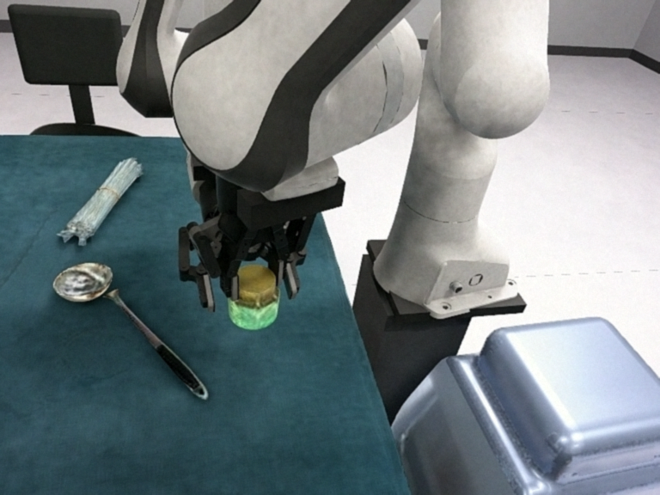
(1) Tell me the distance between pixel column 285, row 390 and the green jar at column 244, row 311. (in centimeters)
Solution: 12.8
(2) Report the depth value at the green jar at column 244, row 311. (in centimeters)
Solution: 56.1
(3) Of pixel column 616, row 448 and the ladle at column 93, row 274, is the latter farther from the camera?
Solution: Yes.
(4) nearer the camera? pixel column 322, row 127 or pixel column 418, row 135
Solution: pixel column 322, row 127
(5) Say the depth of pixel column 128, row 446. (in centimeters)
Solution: 54.7
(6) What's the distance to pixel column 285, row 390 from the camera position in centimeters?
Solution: 62.5
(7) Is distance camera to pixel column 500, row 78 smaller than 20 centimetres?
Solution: No.
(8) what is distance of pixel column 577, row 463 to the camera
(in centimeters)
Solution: 59.4
